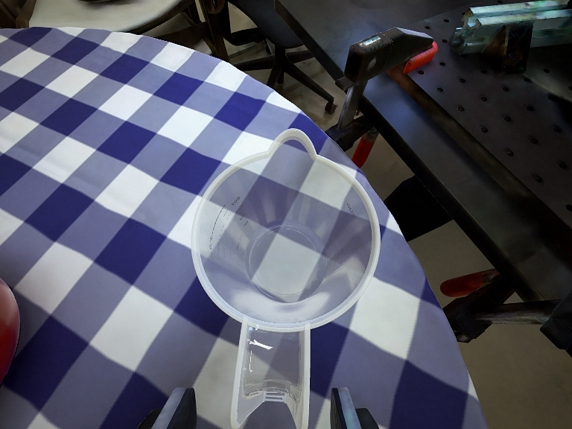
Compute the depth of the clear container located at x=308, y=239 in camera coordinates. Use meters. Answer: Its depth is about 0.177 m.
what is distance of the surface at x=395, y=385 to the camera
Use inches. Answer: That's 5.6 in.
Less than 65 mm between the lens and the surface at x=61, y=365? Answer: No
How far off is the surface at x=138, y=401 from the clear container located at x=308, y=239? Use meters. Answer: Around 0.159 m, point to point.
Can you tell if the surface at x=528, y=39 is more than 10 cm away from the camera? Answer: Yes
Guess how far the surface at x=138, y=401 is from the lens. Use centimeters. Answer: Close to 14.1 cm.
